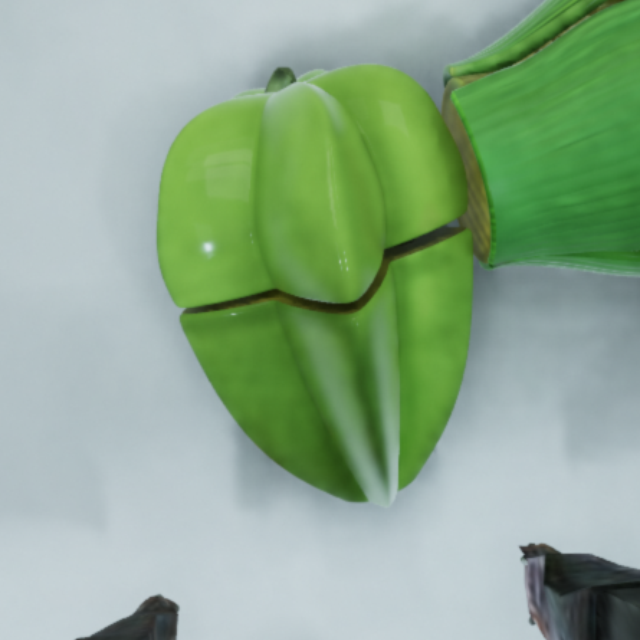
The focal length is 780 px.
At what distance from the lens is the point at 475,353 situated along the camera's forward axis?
0.546 feet

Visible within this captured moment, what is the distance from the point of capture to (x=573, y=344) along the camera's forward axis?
0.550 ft

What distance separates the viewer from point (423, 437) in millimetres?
148

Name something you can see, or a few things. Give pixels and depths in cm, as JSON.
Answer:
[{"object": "toy star fruit", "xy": [226, 204], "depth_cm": 12.0}]

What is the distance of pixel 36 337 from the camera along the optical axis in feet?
0.520

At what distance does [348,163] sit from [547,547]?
0.250 ft

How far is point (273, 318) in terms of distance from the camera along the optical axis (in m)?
0.126

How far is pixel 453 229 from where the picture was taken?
0.449 ft

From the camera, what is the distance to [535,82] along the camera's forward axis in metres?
0.121

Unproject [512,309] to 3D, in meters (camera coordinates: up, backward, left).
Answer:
(0.001, -0.164, -0.040)

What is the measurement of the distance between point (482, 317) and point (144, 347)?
7.0cm

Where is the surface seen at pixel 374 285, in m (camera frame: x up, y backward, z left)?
(0.005, -0.121, -0.008)

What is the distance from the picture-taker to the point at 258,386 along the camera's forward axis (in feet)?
0.436

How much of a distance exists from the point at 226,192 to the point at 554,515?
4.37 inches
